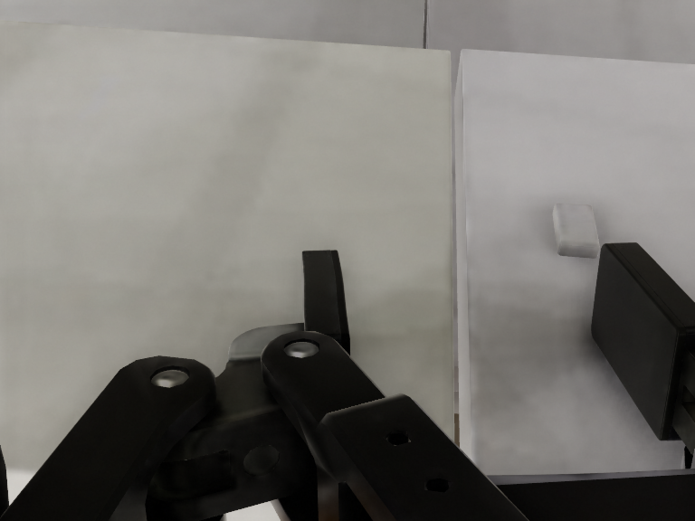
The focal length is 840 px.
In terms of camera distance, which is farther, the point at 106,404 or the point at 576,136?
the point at 576,136

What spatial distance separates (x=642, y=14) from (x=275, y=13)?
27.0 centimetres

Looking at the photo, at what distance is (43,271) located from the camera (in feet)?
0.599

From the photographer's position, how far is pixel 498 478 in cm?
9.8

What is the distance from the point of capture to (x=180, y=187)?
0.673 feet

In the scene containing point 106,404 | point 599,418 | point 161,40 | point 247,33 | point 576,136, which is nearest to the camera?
point 106,404

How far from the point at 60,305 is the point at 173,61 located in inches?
3.96

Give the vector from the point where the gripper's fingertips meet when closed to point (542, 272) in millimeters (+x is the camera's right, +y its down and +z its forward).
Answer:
(19, -2, 14)

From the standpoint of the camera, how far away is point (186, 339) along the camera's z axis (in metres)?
0.169

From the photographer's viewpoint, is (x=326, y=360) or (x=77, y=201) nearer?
(x=326, y=360)

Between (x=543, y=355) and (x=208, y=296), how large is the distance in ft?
0.232

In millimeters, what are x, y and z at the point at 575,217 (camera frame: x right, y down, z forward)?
(53, -10, 194)

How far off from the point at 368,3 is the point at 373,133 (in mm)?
422

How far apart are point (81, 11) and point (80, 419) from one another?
1.806 ft

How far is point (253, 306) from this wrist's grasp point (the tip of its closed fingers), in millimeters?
45

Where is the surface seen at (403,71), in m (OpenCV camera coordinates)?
(0.016, -0.056, 0.248)

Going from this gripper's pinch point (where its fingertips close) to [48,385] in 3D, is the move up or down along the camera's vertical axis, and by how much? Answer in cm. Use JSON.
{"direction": "down", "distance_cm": 1.9}

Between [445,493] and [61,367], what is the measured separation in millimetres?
103

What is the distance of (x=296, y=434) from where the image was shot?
0.119 meters

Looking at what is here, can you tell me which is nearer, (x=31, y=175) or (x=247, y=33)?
(x=31, y=175)

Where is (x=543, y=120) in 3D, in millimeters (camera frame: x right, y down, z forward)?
(54, -38, 229)

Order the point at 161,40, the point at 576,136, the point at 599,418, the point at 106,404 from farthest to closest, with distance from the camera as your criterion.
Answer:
1. the point at 161,40
2. the point at 576,136
3. the point at 599,418
4. the point at 106,404

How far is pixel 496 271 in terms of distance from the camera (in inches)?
7.29

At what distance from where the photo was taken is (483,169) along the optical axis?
0.212 meters

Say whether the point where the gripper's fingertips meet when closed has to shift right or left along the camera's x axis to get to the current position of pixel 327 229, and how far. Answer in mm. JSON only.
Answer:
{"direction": "left", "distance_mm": 29}

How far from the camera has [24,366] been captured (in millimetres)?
163

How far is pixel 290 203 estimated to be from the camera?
0.202 meters
